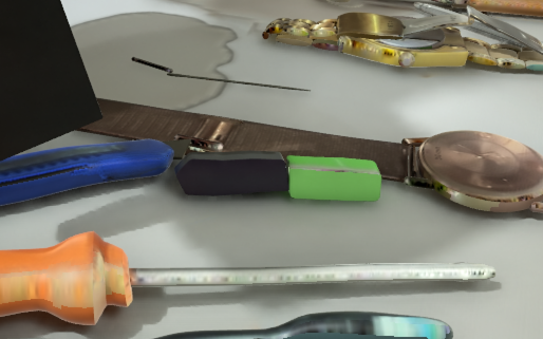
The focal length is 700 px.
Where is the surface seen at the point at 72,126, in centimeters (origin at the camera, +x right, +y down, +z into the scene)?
(-4.2, -0.9, 14.9)

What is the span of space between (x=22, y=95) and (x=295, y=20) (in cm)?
16.8

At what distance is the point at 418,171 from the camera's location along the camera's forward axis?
198 mm

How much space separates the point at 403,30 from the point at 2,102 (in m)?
0.178

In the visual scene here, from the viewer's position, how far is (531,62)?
27.3cm

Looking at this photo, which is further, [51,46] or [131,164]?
[131,164]

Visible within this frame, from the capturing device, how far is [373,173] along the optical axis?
0.607ft

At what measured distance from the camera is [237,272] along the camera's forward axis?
14.6 centimetres

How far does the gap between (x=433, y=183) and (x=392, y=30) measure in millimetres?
104

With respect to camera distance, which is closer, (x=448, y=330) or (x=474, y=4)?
(x=448, y=330)

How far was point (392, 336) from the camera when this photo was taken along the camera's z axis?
0.126 metres

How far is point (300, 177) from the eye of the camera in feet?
0.601

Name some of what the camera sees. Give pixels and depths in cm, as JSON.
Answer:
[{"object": "orange screwdriver", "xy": [72, 278], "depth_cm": 13.1}, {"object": "tracing wheel", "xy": [539, 6], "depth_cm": 32.8}, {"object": "gold watch", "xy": [385, 31], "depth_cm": 27.5}]

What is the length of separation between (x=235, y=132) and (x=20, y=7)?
8.9cm

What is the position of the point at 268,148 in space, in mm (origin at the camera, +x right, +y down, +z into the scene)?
(-1, -6, 206)

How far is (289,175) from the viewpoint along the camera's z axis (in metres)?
0.183

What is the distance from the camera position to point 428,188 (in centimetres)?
19.1

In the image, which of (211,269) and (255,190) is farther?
(255,190)
